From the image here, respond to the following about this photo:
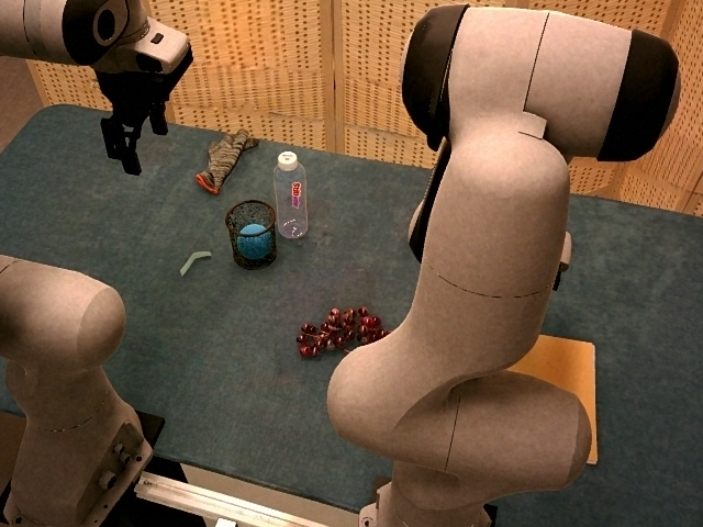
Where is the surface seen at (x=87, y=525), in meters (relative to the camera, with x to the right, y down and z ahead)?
(-0.359, 0.356, 0.961)

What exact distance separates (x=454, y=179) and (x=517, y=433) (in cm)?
25.4

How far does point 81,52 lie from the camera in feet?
2.491

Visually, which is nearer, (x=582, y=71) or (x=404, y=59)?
(x=582, y=71)

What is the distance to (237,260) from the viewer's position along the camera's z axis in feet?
4.163

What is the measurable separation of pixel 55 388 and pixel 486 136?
22.79 inches

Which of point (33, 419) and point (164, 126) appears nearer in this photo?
point (33, 419)

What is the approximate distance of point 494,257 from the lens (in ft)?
1.756

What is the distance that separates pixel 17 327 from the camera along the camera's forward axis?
28.89 inches

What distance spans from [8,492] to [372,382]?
2.084 ft

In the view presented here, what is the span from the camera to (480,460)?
0.660m

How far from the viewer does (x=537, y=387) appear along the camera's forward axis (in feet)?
2.221

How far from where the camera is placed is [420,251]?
0.952 metres

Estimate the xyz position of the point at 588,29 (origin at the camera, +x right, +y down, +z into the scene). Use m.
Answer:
(0.178, -0.177, 0.544)

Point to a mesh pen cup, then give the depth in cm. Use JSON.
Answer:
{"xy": [269, 260], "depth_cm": 127.1}

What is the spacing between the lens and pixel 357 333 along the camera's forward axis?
45.45 inches

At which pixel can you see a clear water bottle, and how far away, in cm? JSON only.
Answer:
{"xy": [286, 182], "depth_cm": 120.7}

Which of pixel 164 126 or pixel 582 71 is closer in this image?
pixel 582 71

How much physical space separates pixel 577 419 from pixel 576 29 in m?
0.341
